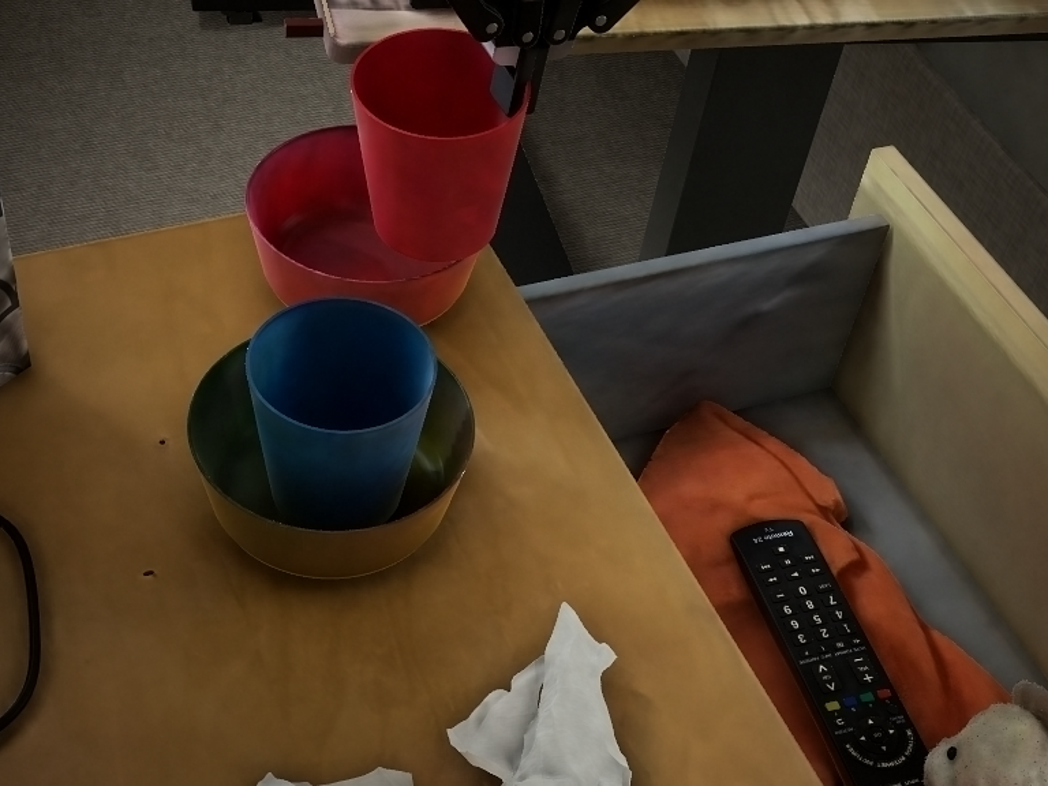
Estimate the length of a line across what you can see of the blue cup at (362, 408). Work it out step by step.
Physical size ≈ 7.2 cm
Edges: (257, 430), (430, 395)
Size in the image = sqrt((430 - 257)^2 + (430 - 395)^2) = 177 px
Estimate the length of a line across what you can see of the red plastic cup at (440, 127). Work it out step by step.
Physical size ≈ 10.4 cm
Edges: (440, 27), (440, 261)
Size in the image = 261 - 27 = 234 px
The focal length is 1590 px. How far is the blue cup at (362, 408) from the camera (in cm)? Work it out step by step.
Depth = focal length * physical size / size in the image = 1590 * 7.2 / 177 = 64.7 cm
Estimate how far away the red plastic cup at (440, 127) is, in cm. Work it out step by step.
Depth = focal length * physical size / size in the image = 1590 * 10.4 / 234 = 70.7 cm
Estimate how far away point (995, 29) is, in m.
1.13
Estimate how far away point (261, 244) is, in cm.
74.8
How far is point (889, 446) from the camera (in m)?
1.07
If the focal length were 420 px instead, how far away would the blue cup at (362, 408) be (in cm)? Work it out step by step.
Depth = focal length * physical size / size in the image = 420 * 7.2 / 177 = 17.1 cm
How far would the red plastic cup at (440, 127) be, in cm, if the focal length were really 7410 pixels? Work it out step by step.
Depth = focal length * physical size / size in the image = 7410 * 10.4 / 234 = 329.3 cm
